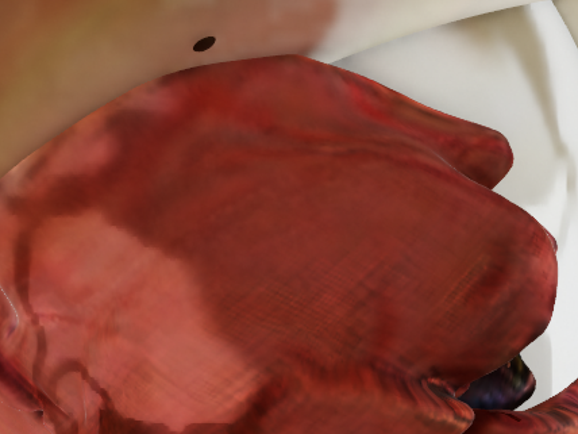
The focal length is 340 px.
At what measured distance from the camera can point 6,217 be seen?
0.09 meters

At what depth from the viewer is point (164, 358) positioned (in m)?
0.09

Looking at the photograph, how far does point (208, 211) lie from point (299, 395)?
2.47 inches

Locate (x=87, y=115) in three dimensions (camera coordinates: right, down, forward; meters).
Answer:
(-0.060, -0.032, 0.086)

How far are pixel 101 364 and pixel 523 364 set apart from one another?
7.16 inches

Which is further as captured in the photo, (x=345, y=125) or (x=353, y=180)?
(x=345, y=125)

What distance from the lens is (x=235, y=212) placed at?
0.339ft

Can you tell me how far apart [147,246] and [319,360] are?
2.67 inches

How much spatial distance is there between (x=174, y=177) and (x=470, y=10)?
0.617 feet

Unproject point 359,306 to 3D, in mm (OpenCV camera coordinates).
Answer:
(23, 29, 106)

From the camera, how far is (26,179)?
0.274 ft

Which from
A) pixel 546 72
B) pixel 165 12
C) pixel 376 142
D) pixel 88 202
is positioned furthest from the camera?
pixel 546 72

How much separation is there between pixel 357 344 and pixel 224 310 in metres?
0.05

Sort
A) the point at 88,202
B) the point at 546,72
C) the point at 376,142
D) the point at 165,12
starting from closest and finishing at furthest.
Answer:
the point at 165,12, the point at 88,202, the point at 376,142, the point at 546,72

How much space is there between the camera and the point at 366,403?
0.09 meters

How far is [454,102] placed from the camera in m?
0.17

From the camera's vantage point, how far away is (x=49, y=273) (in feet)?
0.34

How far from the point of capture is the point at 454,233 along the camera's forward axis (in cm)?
10.5

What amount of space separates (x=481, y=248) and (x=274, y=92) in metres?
0.09

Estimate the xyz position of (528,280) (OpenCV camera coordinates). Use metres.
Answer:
(0.080, 0.019, 0.092)

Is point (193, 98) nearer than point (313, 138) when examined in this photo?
Yes

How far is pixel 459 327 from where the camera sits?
3.88 inches

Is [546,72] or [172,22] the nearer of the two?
[172,22]
